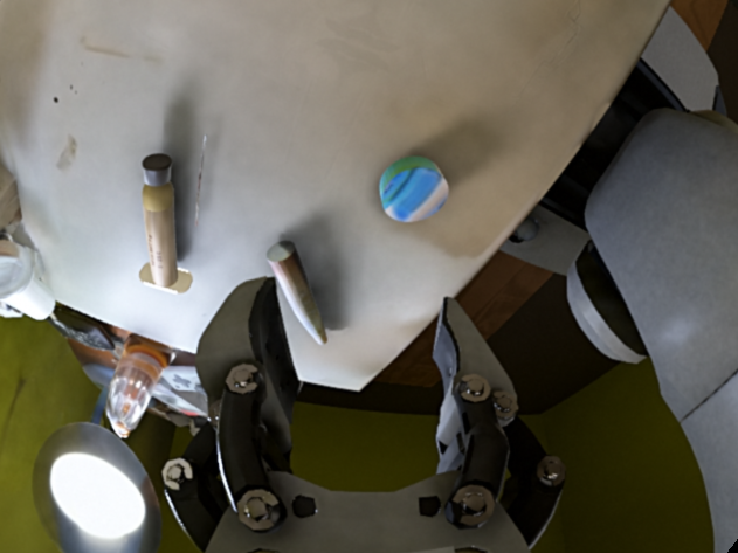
1. how far is the tapered tube at 303,299 off the gripper centerline, left or right? Roughly is fine. Reply in plain English.
For the tapered tube at 303,299: 4 centimetres left.
2. closer to the fingers: pixel 630,178 or pixel 145,178
Reply in plain English.
That would be pixel 145,178.
3. Suppose you drive the end effector forward by 2.6 centimetres. Would you still come up short of the beige flux syringe at 158,199? Return a boolean.
true
4. Please say whether the beige flux syringe at 158,199 lies to the right of the robot's hand. Return a boolean.
false
5. Does the end effector have to travel left to line up with pixel 55,323? Return a boolean.
true
